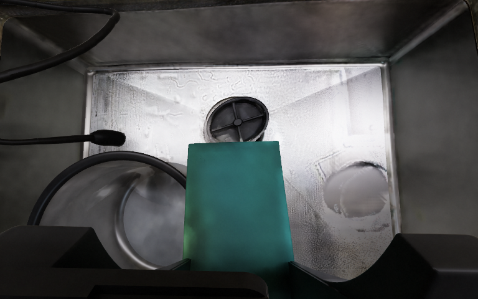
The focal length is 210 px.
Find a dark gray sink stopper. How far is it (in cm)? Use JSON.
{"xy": [231, 116], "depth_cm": 34.9}
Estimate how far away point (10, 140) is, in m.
0.218
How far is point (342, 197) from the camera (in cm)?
34.3
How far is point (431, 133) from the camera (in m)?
0.278
